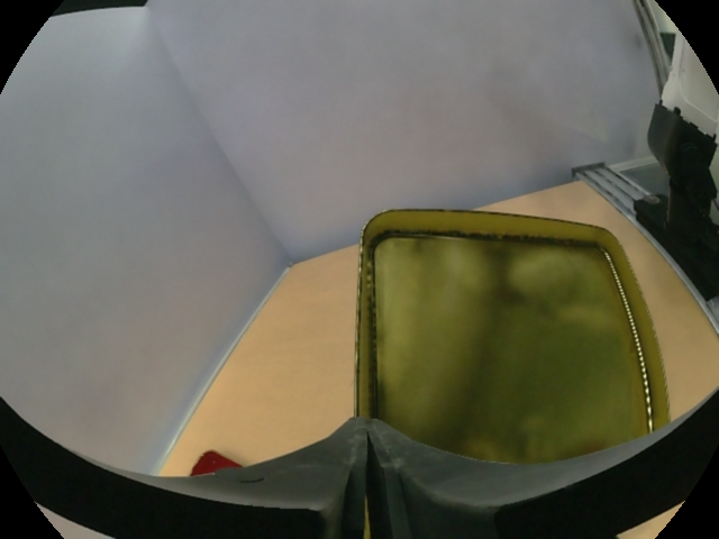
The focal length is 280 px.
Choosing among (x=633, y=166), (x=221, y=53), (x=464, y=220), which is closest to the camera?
(x=464, y=220)

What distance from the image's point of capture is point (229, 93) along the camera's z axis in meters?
0.51

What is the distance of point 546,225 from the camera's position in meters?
0.13

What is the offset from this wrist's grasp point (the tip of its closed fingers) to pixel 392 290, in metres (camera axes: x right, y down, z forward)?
(0.013, -0.040, 0.038)

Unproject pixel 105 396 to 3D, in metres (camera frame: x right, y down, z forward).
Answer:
(-0.406, 0.204, 0.271)

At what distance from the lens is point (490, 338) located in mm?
111

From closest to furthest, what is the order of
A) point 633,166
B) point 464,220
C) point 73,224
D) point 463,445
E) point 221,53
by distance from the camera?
point 463,445 → point 464,220 → point 73,224 → point 633,166 → point 221,53

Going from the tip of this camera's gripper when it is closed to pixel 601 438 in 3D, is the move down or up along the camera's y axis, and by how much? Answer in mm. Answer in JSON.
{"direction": "down", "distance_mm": 35}

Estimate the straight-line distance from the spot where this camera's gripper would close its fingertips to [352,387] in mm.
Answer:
225

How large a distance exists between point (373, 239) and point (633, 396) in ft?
0.59

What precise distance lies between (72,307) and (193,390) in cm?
27.3

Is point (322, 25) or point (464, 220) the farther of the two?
point (322, 25)

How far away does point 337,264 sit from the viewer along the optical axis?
0.58 meters

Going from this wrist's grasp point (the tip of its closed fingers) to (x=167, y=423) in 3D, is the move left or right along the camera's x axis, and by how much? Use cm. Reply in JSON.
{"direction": "left", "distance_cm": 34.5}

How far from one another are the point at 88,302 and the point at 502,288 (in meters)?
0.53

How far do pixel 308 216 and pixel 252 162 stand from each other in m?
0.20

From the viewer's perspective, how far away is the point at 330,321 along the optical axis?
42.1cm

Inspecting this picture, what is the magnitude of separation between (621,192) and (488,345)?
0.47 metres

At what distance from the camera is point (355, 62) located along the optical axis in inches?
16.89

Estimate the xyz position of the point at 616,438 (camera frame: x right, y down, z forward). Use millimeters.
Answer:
(134, 88, 79)

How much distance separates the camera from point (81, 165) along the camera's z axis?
11.25 inches

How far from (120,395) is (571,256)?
58.7cm

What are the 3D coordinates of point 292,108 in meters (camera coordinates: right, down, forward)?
(-0.144, -0.348, 0.513)

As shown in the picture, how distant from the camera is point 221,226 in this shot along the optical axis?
57.7 centimetres

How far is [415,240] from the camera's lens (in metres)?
0.14

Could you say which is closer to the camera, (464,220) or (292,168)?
(464,220)
